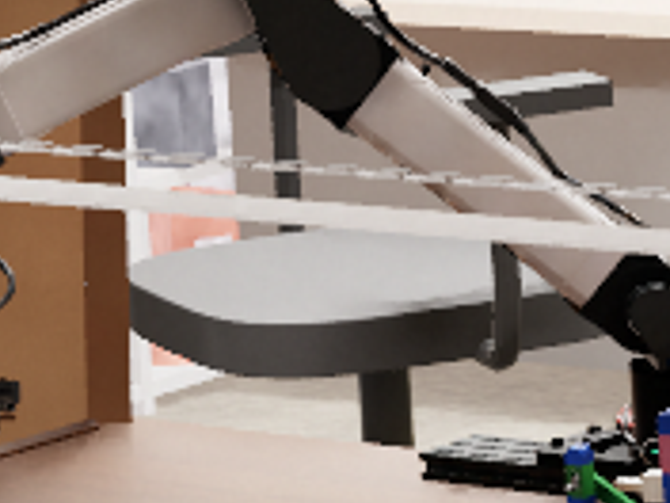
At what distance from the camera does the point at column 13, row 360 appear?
I'd say 4.30 m.
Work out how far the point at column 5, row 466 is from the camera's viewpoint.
4.25 m, roughly.
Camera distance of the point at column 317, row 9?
Close to 3.89 m.
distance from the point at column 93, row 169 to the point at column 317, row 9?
Best guess: 0.48 m.
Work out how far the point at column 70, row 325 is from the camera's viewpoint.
4.34 m or so.
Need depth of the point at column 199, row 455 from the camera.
Roughly 4.25 m.
